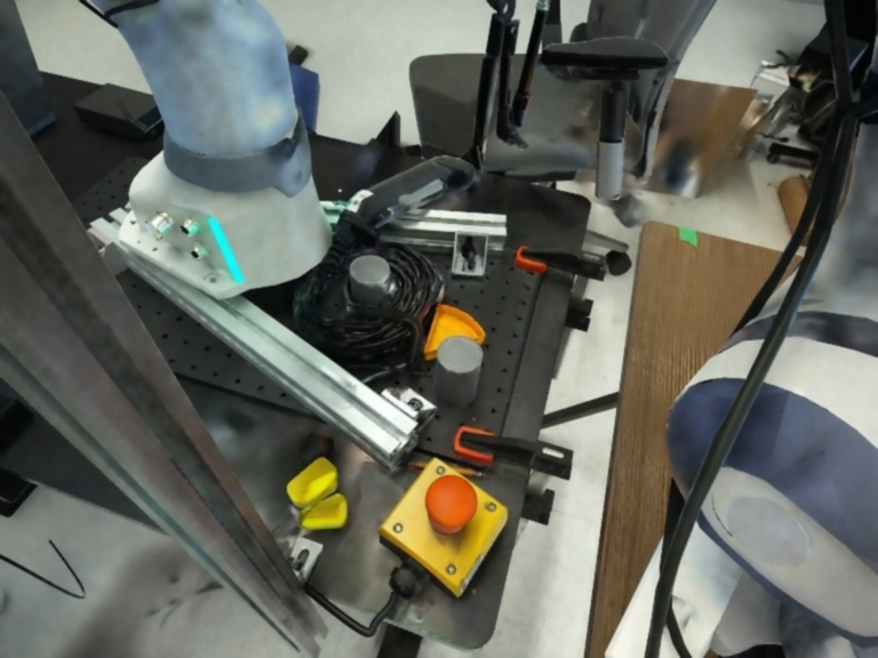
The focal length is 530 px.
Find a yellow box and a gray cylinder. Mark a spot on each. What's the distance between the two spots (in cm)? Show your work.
Yellow box: at (441, 512), depth ≈ 37.1 cm
Gray cylinder: at (462, 351), depth ≈ 49.3 cm
Gap in the image plane ≈ 10.9 cm
Depth gap = 49.3 − 37.1 = 12.2 cm
Distance = √(gap in the image plane² + depth gap²) = √(10.9² + 12.2²) = 16.4 cm
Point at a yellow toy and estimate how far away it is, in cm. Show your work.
Pixel: (328, 516)
Opposite edges: (303, 528), (347, 506)
Size in pixels = √((347 − 303)² + (528 − 506)²) = 49 px
Actual size ≈ 4.0 cm
Depth = focal length × actual size ÷ size in pixels = 530 × 4.0 ÷ 49 = 43.3 cm
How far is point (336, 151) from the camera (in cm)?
81.1
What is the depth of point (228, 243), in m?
0.489
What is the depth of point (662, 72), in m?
1.043
